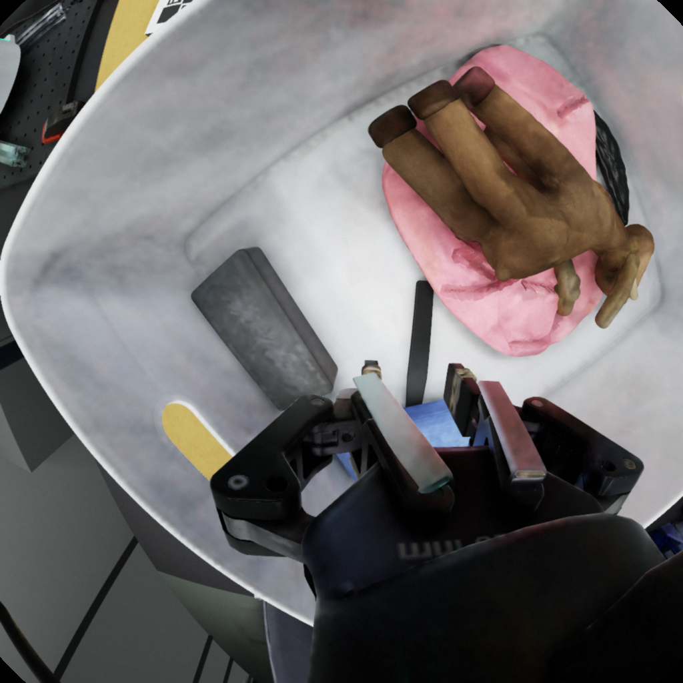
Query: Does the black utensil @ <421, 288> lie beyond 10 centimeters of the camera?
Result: Yep
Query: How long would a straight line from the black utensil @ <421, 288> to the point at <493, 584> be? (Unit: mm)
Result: 204 millimeters
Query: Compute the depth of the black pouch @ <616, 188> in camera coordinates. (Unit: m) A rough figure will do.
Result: 0.17 meters
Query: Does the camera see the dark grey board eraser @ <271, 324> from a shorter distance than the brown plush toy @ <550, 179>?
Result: Nope
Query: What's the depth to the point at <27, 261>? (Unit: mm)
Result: 84 millimeters
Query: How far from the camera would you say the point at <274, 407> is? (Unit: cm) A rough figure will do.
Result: 22 centimeters
